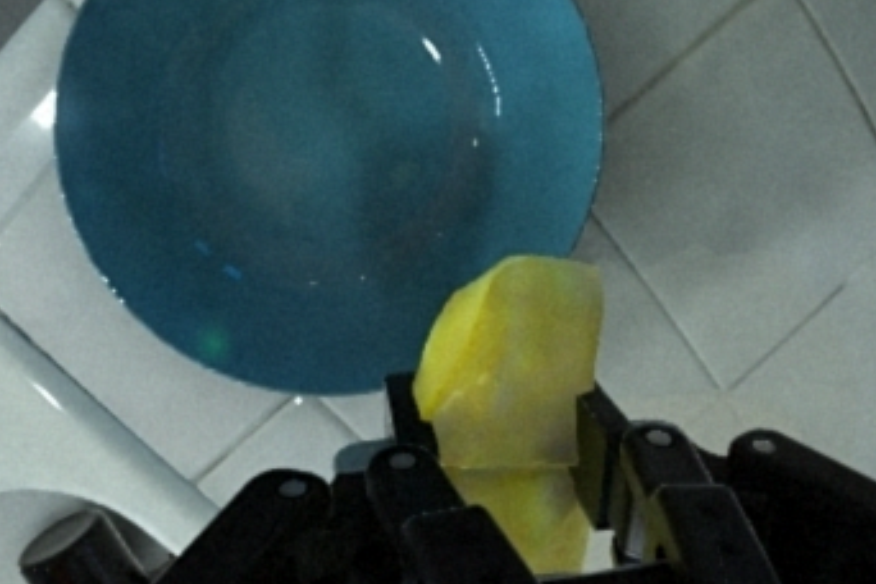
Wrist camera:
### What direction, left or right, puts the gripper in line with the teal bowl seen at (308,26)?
Left

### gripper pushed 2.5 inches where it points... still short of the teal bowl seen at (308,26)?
Yes

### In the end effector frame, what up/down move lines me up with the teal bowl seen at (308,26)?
3.4 inches up

